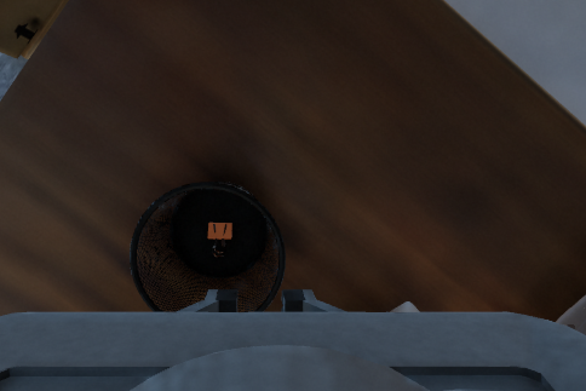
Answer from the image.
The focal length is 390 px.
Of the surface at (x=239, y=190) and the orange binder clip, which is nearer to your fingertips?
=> The surface at (x=239, y=190)
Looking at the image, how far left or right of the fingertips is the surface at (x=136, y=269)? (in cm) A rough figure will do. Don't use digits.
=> Seven centimetres to the left
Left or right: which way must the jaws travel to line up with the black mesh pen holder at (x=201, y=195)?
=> Left
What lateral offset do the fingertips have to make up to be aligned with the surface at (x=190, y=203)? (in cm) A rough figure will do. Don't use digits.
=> Five centimetres to the left
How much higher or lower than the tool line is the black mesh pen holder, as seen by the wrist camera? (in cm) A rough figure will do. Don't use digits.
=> Four centimetres up
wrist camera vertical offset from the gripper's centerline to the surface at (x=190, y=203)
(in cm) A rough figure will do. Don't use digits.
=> Three centimetres up
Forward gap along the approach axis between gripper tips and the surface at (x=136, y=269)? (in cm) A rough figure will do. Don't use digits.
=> Three centimetres
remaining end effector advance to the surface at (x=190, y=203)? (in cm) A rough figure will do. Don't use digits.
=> Thirteen centimetres
